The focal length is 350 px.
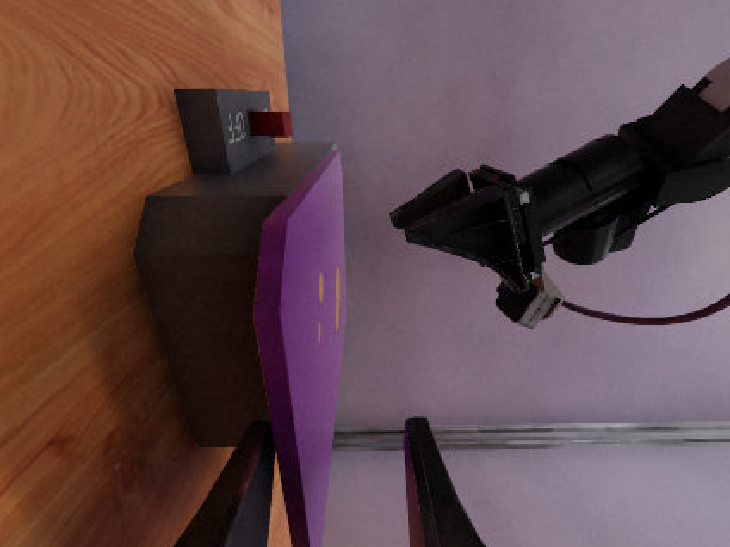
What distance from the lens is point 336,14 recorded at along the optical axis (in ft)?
1.36

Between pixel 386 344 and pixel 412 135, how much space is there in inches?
12.84

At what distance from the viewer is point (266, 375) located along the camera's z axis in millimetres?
83

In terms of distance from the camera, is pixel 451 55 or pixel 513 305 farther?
pixel 451 55

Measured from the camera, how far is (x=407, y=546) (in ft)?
1.61

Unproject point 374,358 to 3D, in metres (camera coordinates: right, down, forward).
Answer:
(0.017, 0.145, 0.599)

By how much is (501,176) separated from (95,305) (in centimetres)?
27.6

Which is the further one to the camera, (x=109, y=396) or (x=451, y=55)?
(x=451, y=55)

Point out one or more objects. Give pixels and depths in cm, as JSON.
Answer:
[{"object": "cover", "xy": [298, 293], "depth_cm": 9.6}]

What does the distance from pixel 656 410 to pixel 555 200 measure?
1.969 ft

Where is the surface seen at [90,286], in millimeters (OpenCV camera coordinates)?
(-80, 4, 106)

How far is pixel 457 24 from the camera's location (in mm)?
417

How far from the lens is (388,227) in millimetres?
512

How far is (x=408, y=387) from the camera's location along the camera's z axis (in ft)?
2.04

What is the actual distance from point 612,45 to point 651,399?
588 mm

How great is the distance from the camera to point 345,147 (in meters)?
0.47

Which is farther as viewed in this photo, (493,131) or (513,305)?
(493,131)

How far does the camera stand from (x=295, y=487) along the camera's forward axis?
10.0 cm
